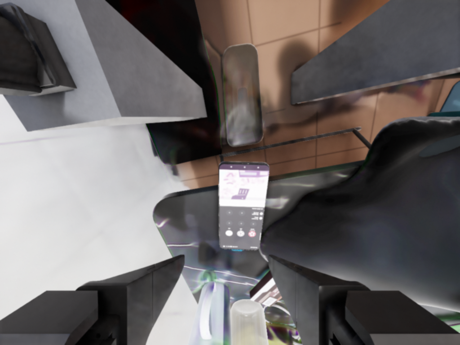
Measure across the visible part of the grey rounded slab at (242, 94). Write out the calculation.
Real size ≈ 17.1 cm
Opposite edges: (223, 96), (260, 93)
Apparent size = √((260 − 223)² + (96 − 93)²) = 37 px
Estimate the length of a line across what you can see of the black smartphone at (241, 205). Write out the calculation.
Real size ≈ 7.2 cm
Opposite edges: (218, 205), (265, 206)
Apparent size = √((265 − 218)² + (206 − 205)²) = 47 px
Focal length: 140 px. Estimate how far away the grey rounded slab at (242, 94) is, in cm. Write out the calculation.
Distance from the camera = focal length × real size / apparent size = 140 × 17.1 / 37 = 64.7 cm
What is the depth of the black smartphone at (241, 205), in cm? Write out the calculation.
Distance from the camera = focal length × real size / apparent size = 140 × 7.2 / 47 = 21.4 cm
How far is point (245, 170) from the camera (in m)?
0.192
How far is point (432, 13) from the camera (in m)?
0.205
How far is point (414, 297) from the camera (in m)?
0.238
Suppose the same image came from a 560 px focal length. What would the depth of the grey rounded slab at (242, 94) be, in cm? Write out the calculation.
Distance from the camera = focal length × real size / apparent size = 560 × 17.1 / 37 = 258.8 cm
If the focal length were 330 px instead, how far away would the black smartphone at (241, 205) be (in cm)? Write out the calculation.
Distance from the camera = focal length × real size / apparent size = 330 × 7.2 / 47 = 50.6 cm
